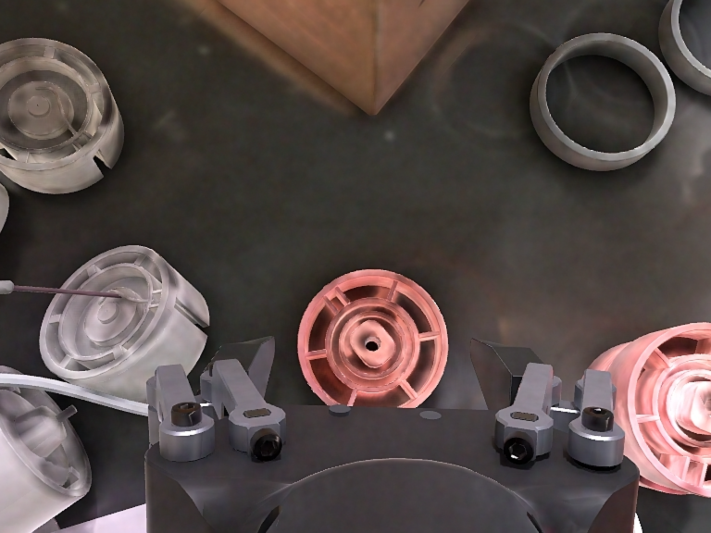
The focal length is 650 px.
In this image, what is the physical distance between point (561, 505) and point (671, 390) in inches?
4.94

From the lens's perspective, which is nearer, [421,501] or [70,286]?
[421,501]

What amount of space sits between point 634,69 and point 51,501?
279mm

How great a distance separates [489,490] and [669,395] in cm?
14.8

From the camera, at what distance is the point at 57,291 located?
0.212 m

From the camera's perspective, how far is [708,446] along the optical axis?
20.9 cm

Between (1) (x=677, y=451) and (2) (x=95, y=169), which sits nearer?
(1) (x=677, y=451)

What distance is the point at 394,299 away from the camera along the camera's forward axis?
0.257 meters

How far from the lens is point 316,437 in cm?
12.9

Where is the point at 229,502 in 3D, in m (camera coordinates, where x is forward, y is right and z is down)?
(0.108, -0.021, 0.039)

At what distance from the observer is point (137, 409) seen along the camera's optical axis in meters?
0.220

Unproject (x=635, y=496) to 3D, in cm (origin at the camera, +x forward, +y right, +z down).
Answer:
(11.9, 5.2, 4.2)

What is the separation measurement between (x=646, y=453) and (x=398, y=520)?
0.509 feet

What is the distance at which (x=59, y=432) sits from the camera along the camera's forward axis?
218 millimetres

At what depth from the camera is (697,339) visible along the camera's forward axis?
23.0 centimetres

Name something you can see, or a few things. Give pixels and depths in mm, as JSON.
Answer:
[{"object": "grey ring", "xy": [558, 146], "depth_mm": 265}]

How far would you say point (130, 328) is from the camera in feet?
0.731
